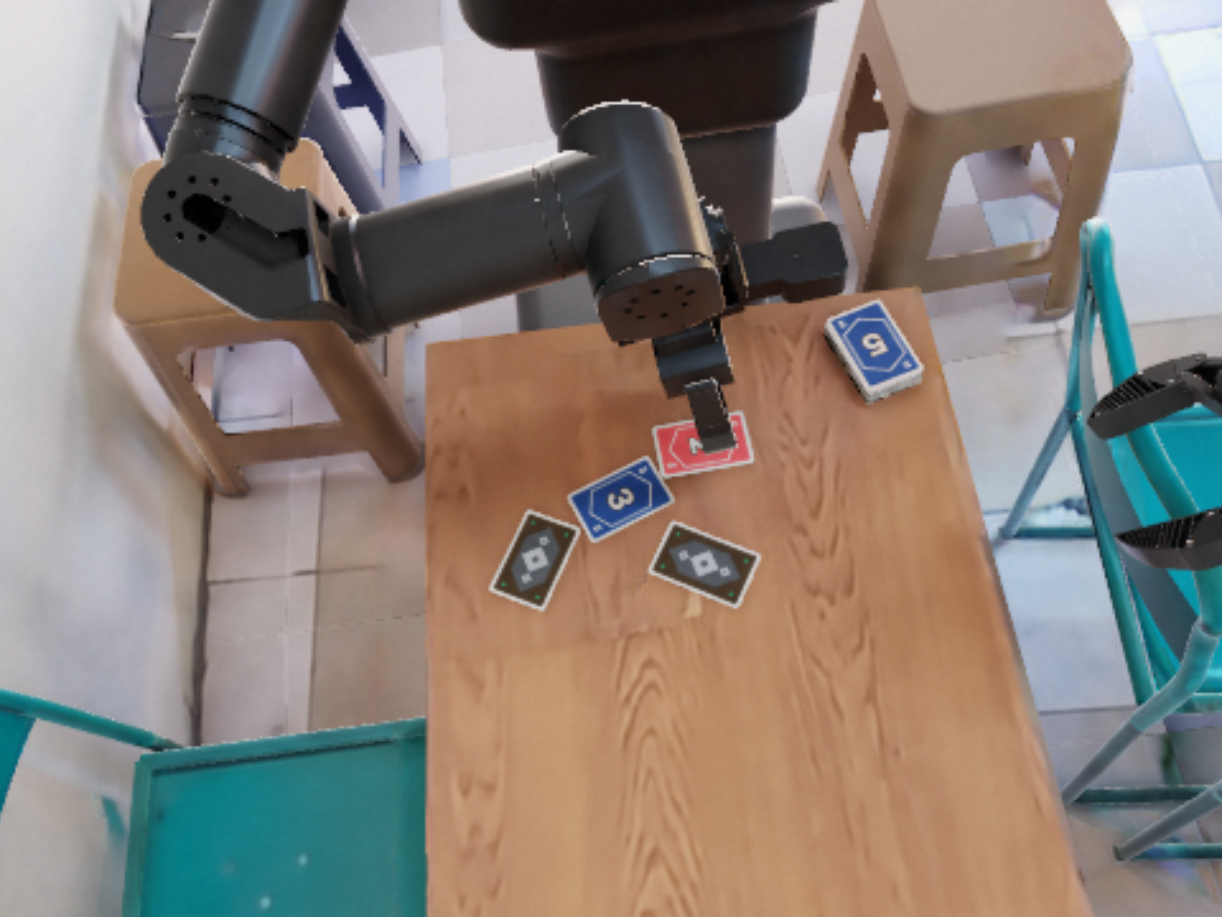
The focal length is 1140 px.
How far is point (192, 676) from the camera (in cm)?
173.1
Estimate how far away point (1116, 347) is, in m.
0.91
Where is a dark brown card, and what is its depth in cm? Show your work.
Pixel: (535, 584)
Opposite edges: (516, 600), (553, 519)
Span in pixels = √((553 - 516)² + (600 - 519)²) = 89 px
Actual span ≈ 8.1 cm
Depth = focal length × actual span / span in pixels = 1140 × 8.1 / 89 = 103.8 cm
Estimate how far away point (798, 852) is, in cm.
86.9
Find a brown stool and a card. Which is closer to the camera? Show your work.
Brown stool: at (1070, 85), depth ≈ 144.2 cm
Card: at (688, 556), depth ≈ 98.9 cm
Depths: 98.9 < 144.2
Closer: card
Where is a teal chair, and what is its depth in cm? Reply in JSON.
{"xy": [367, 831], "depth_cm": 119.3}
